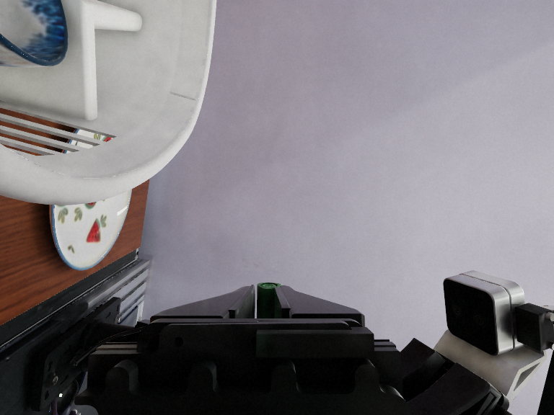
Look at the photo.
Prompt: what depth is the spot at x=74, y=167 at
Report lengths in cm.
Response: 16.3 centimeters

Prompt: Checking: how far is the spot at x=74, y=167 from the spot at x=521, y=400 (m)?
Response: 1.071 meters

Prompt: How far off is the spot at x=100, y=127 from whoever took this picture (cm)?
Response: 24.2 centimeters

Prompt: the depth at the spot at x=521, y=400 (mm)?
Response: 843 millimeters

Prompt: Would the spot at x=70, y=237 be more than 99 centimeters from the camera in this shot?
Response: no

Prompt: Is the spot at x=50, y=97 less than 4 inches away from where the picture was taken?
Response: no

